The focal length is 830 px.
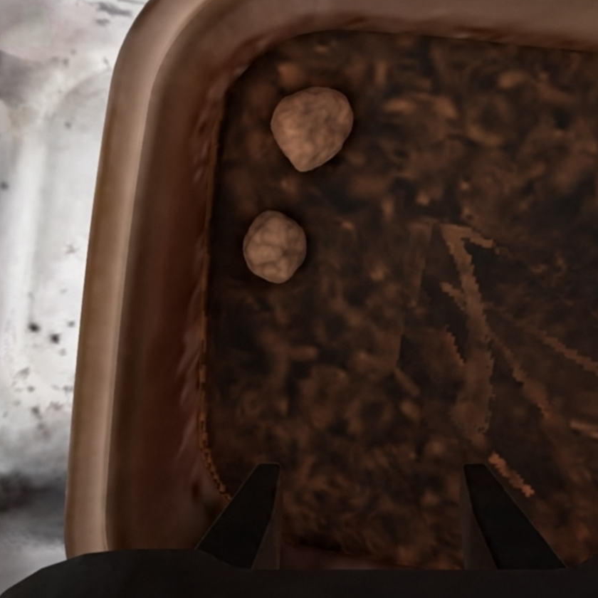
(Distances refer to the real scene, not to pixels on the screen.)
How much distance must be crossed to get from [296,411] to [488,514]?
0.149 meters

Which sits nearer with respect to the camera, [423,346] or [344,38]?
[344,38]

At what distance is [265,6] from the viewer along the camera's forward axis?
0.703 ft

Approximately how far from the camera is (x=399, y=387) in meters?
0.275

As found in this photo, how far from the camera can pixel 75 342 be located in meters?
0.415

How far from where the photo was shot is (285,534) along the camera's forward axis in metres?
0.287

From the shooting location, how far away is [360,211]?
0.848ft

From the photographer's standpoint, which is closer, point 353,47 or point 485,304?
point 353,47

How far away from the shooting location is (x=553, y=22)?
0.714ft

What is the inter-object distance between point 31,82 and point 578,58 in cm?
27.1

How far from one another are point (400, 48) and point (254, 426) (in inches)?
5.21

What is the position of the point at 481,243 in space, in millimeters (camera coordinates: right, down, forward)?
(58, -18, 259)

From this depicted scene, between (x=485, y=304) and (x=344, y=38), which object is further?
(x=485, y=304)

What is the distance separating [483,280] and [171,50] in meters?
0.122

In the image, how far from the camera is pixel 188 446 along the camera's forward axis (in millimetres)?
273

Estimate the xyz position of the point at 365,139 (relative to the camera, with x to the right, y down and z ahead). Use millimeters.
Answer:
(21, -49, 252)

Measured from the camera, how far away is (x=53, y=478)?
1.326 feet
